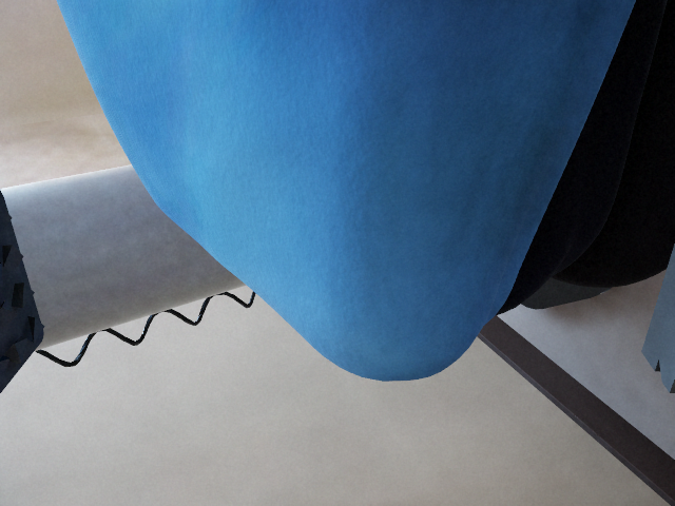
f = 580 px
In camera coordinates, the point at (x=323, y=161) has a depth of 87 millimeters.
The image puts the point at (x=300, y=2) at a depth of 79 millimeters.
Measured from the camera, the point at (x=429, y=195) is 81 millimeters away.
